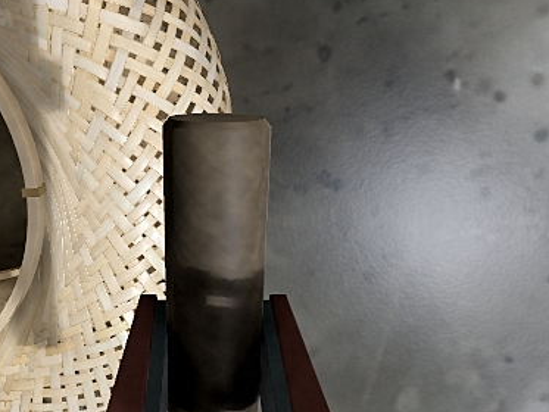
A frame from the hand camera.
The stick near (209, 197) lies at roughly 12 centimetres from the camera.
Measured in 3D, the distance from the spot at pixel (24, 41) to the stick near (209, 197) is 21 centimetres.
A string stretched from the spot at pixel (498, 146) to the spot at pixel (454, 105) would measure 6 centimetres.
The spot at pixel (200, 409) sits 13 centimetres from the camera.
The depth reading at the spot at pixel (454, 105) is 55 centimetres.
